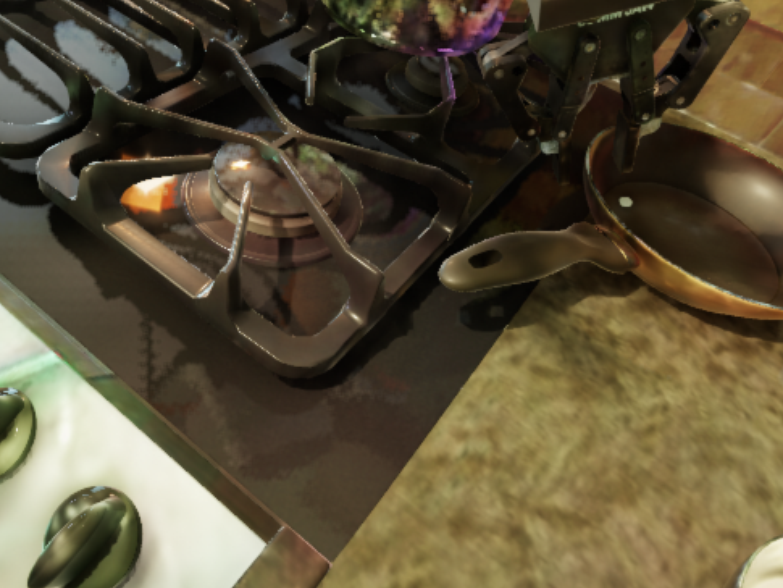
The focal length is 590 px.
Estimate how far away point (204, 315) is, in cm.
30.9
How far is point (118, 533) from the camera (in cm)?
26.2
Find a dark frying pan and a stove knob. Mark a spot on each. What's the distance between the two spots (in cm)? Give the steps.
Dark frying pan: at (738, 215), depth ≈ 48.3 cm
Stove knob: at (86, 538), depth ≈ 24.6 cm
Gap across the image ≈ 48.0 cm
Depth gap = 48.3 - 24.6 = 23.7 cm
Straight-line distance = sqrt(gap across the image^2 + depth gap^2) = sqrt(48.0^2 + 23.7^2) = 53.5 cm
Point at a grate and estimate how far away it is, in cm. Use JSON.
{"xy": [226, 302], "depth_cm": 29.5}
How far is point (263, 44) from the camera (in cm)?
49.1
